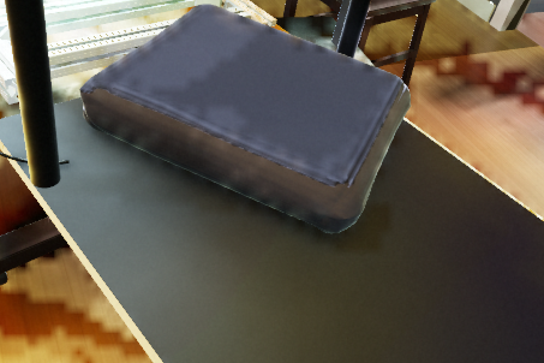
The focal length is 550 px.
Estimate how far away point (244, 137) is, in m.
0.71
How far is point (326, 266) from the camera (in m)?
0.69
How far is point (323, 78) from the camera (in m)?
0.86
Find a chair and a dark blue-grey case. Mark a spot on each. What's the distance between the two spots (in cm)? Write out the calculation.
Chair: pixel (383, 7), depth ≈ 199.4 cm
Dark blue-grey case: pixel (202, 79), depth ≈ 78.9 cm
Difference across the image ≈ 59.9 cm
Depth difference = 199.4 - 78.9 = 120.5 cm
Total distance = √(difference across the image² + depth difference²) = √(59.9² + 120.5²) = 134.6 cm
